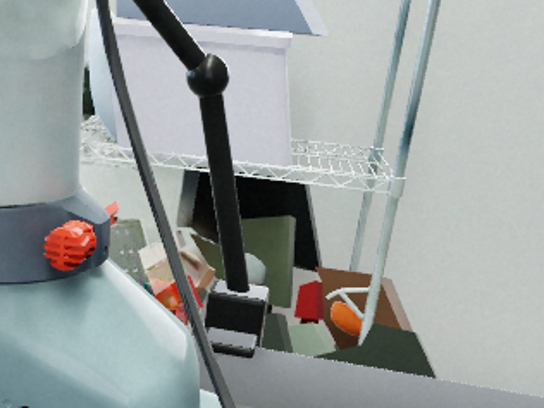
is point 88,317 closer than 0.1 metres to the camera
Options: Yes | No
No
Please tell me the depth of point 90,324 as seen from the camera.
Options: 0.573 metres | 0.347 metres
0.347 metres
Quick sanity check: point 298,26 more than 1 metre out from the camera?
Options: Yes | No
Yes
Distance from camera to point 269,267 minus distance to point 18,295: what is it?
Options: 0.942 metres | 1.429 metres
1.429 metres
Range to point 267,400?
Options: 0.345 metres | 0.598 metres | 1.801 metres | 1.038 metres
0.598 metres
Tell me the distance between point 133,312 and point 269,267.
Options: 0.646 metres | 6.523 metres | 1.396 metres | 3.018 metres
1.396 metres
